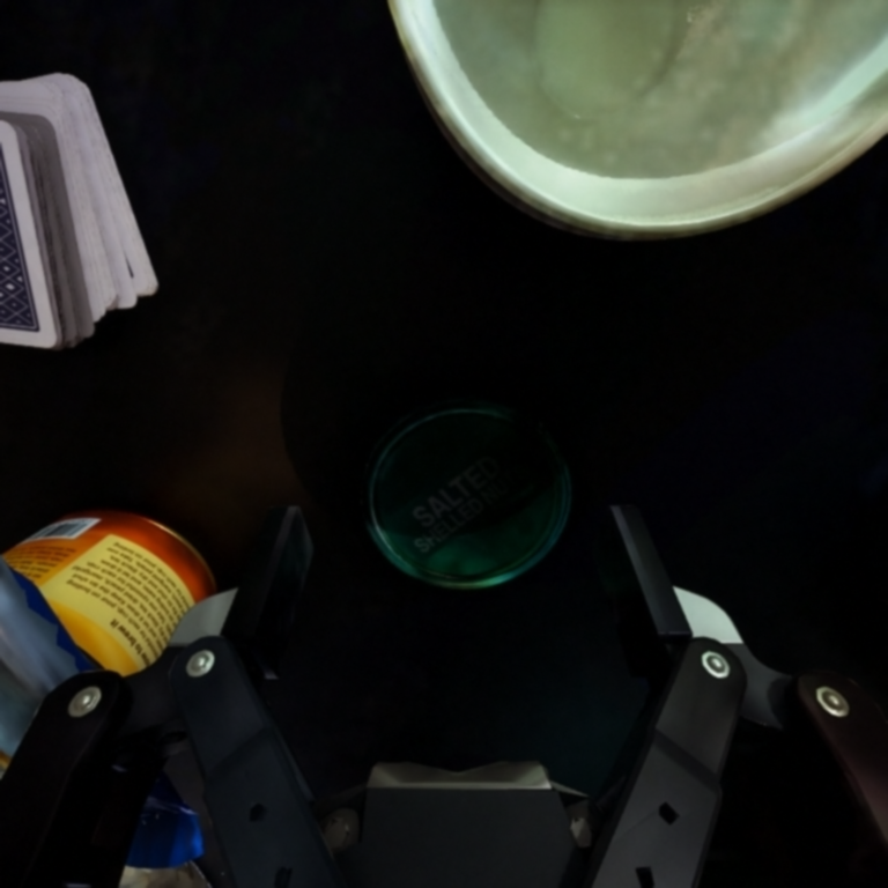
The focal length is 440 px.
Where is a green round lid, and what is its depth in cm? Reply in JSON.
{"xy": [459, 496], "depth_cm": 17.9}
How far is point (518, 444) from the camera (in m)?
0.171
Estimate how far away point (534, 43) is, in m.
0.124
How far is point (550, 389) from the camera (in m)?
0.169
